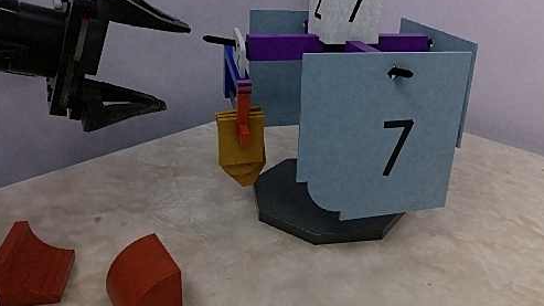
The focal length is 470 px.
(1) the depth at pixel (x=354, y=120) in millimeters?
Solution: 359
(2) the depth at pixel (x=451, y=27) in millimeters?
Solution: 717
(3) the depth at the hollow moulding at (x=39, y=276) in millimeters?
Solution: 380
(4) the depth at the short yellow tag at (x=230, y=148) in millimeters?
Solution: 444
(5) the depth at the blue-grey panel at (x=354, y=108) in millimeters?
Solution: 355
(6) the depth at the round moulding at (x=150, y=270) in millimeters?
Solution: 351
